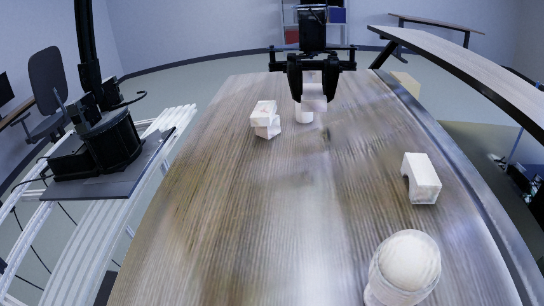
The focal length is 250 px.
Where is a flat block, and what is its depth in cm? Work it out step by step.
Position in the image: (316, 94)
Endpoints: (301, 97), (326, 97)
Span in pixels = 326 - 301 = 25 px
Physical span ≈ 2.8 cm
Distance from the camera = focal length × physical span / span in pixels = 250 × 2.8 / 25 = 28.0 cm
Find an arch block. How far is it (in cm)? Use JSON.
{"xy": [422, 175], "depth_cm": 25.3}
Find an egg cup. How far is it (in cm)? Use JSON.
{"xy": [391, 299], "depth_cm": 14.2}
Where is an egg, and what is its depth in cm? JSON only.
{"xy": [420, 254], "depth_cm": 13.0}
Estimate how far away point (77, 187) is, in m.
0.309
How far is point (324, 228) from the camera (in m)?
0.248
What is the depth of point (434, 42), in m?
0.400
